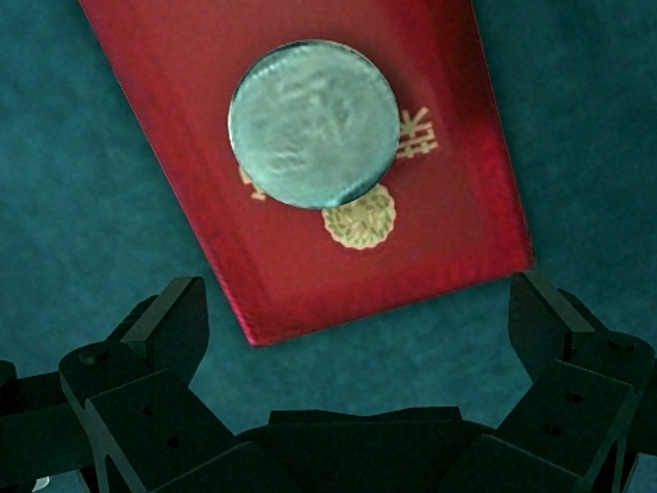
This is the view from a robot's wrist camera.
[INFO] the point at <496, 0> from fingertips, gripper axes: right 6 centimetres, up 9 centimetres, forward 10 centimetres
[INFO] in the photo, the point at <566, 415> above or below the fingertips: below
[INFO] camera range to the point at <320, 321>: 27 centimetres
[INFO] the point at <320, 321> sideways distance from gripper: left 2 centimetres
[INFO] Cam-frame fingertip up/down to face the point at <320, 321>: down
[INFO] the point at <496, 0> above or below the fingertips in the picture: above
